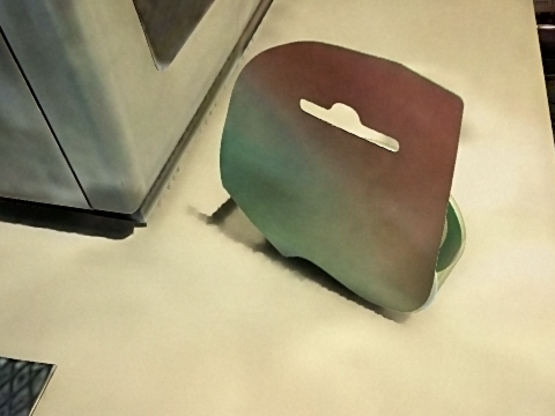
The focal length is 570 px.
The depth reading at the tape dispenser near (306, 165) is 0.191 m.
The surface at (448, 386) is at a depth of 0.197 m.
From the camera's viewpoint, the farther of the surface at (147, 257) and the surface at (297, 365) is the surface at (147, 257).
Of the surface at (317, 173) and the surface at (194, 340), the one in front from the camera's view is the surface at (317, 173).
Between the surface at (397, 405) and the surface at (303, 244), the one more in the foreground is the surface at (397, 405).
